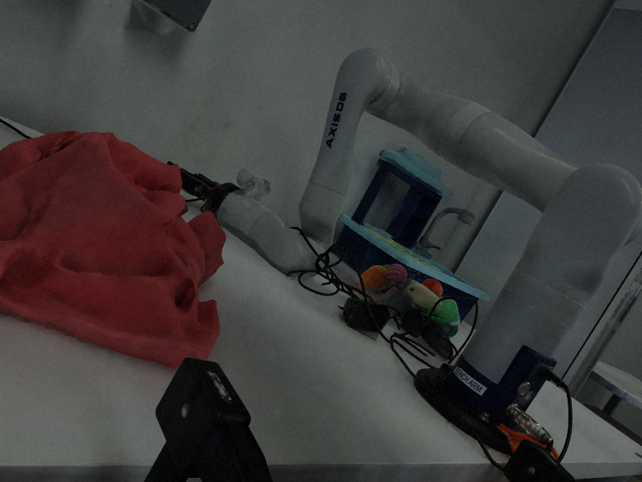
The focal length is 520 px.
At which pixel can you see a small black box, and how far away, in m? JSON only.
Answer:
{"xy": [356, 314], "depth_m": 0.755}

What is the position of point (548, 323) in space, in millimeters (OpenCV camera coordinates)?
(264, 96, 602)

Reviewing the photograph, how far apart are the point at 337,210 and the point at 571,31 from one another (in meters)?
1.219

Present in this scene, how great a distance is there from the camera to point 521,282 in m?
0.621

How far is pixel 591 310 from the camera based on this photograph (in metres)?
1.359

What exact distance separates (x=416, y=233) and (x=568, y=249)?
0.889 metres

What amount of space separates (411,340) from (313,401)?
16.24 inches

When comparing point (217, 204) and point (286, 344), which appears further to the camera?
point (217, 204)

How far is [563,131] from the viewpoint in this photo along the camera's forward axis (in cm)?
154.3

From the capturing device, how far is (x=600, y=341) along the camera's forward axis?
4.340ft

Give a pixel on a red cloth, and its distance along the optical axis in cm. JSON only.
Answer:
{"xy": [69, 231], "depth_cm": 37.2}

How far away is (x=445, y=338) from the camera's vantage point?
911 mm

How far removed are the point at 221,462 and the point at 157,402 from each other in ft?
0.597

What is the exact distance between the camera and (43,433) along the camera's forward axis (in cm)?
25.6

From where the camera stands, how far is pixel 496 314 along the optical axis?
2.083 feet

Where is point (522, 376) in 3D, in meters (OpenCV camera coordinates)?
(0.235, 0.158, 0.604)

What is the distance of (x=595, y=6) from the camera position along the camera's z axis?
1.576 meters

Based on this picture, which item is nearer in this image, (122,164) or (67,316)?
(67,316)

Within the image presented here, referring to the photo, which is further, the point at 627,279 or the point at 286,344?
the point at 627,279
